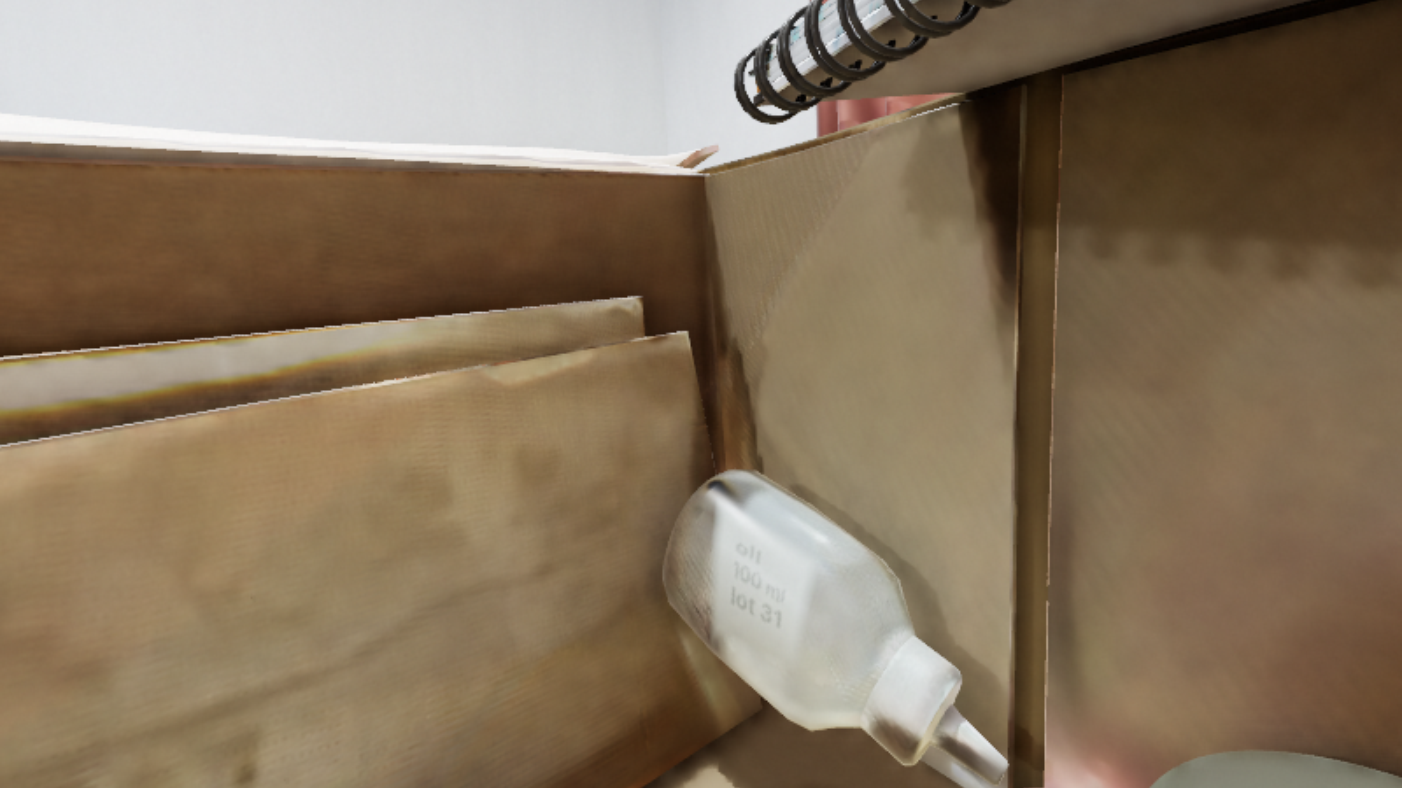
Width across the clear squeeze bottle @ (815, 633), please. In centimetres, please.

5.7 centimetres.

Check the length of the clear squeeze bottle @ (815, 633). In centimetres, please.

8.0 centimetres.

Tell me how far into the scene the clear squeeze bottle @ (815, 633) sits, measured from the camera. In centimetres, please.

19.8 centimetres.

